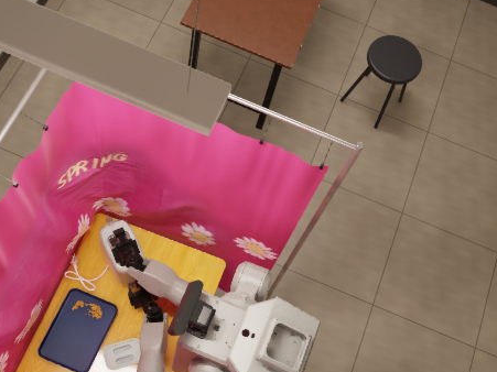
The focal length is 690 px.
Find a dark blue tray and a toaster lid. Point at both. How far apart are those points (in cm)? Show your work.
Dark blue tray: pixel (78, 332), depth ~ 277.5 cm
Toaster lid: pixel (116, 353), depth ~ 275.5 cm
Gap in the image plane ~ 17.3 cm
Depth gap = 277.5 - 275.5 = 2.0 cm
Total distance = sqrt(gap in the image plane**2 + depth gap**2) = sqrt(17.3**2 + 2.0**2) = 17.4 cm
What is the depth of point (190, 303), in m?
2.01
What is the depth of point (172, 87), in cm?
127.1
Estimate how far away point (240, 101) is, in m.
2.03
